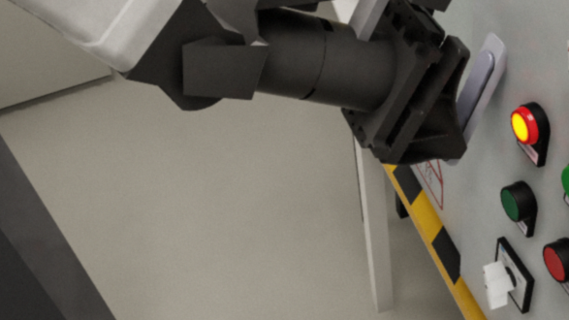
**Question:** How much distance separates the camera from the surface at (18, 52) in feet? Roughly is fine. Just the number.
**Answer:** 7

**Question:** In three-dimensional space, how far apart are the surface at (39, 30) and the surface at (395, 128) in feet? Roughly is fine. Just the number.
**Answer:** 6

**Question:** Camera distance of the surface at (39, 30) in feet? Roughly is fine. Just the number.
**Answer:** 7

**Question:** Between the surface at (243, 144) and the surface at (395, 128), which is at greater depth?
**Answer:** surface at (243, 144)

**Question:** Estimate how far the surface at (104, 205) lies from the surface at (316, 263) in the physical scene. Answer in feet. Roughly is fine. Just the number.
**Answer:** 2

**Question:** Distance from the surface at (243, 144) to the surface at (115, 32) in feet? Roughly is fine. Just the number.
**Answer:** 6

